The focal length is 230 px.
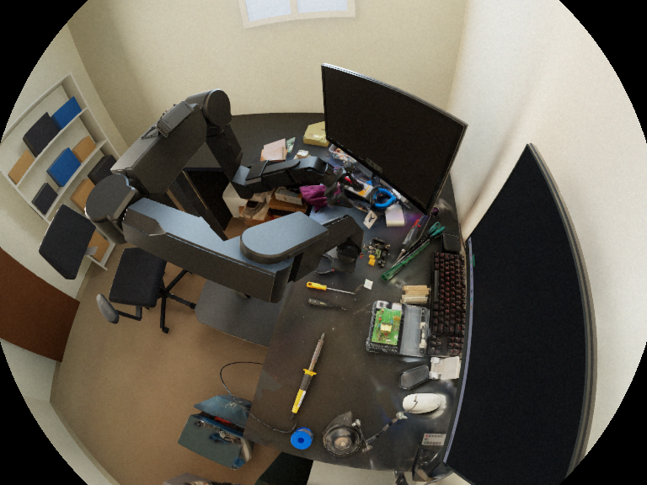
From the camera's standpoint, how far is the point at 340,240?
0.512 m

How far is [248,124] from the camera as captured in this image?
1.379 meters

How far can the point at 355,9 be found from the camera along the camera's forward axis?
2.486 ft

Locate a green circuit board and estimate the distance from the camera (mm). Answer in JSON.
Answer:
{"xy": [385, 322], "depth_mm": 602}

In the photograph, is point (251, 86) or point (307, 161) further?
point (251, 86)

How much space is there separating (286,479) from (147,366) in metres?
1.331

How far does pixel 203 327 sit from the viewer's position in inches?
55.89

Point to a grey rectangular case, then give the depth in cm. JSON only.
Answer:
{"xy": [413, 333], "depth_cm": 63.2}

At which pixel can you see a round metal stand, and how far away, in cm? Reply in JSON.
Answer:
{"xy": [339, 444], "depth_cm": 45.2}

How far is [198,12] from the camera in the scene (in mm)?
783

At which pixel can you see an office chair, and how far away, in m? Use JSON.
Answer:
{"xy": [136, 267], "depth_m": 1.175}

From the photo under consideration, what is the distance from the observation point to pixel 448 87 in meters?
1.001

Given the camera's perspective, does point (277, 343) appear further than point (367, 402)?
Yes

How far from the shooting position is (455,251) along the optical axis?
0.752 metres

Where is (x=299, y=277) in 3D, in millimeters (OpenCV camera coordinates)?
(-45, 65, 428)

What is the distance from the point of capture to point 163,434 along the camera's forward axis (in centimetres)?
96.3

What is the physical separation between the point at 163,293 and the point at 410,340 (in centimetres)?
165.3

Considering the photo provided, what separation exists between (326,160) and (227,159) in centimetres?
52.3

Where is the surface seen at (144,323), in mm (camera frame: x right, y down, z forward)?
(-1459, 663, 1427)

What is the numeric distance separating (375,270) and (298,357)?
0.374 m
